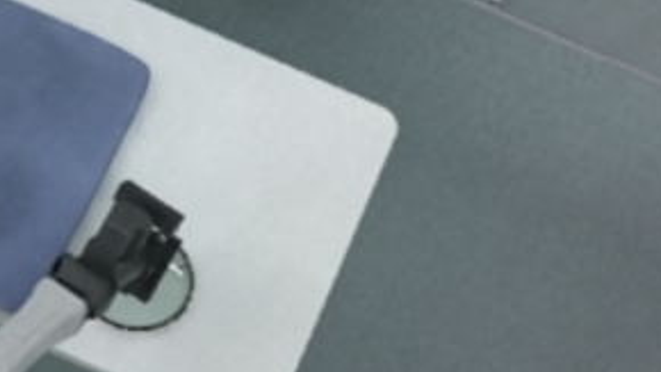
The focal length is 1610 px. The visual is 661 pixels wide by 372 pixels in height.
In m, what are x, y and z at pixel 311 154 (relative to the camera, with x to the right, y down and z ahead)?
(-0.029, -0.048, 2.412)

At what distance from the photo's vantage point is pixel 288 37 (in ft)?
11.41

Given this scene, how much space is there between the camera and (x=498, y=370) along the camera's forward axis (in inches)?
124.39

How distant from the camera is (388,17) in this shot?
11.717 feet

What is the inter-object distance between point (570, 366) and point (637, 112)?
67.2cm

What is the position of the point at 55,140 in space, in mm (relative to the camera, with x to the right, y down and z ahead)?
(-397, -66, 2306)

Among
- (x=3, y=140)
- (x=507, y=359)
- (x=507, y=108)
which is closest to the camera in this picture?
(x=3, y=140)

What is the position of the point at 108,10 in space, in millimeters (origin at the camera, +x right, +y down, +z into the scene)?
(-344, -272, 2469)

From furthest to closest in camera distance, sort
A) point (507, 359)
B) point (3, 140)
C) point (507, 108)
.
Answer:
point (507, 108) → point (507, 359) → point (3, 140)

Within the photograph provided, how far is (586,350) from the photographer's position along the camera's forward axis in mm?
3230

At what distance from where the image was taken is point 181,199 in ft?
7.61

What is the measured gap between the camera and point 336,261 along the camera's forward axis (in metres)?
2.32

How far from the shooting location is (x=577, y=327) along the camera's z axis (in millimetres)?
3253

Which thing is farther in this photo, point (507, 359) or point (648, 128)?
point (648, 128)

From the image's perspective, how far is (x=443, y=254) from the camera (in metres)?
3.27

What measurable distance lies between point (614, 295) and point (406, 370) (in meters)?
0.49

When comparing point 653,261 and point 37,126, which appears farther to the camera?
point 653,261

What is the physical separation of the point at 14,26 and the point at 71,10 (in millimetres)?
102

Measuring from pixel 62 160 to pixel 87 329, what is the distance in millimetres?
263

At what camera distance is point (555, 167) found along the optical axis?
345.2cm

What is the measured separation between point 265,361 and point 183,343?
0.12 metres

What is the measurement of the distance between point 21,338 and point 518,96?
1.91 metres

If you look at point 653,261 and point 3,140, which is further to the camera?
point 653,261
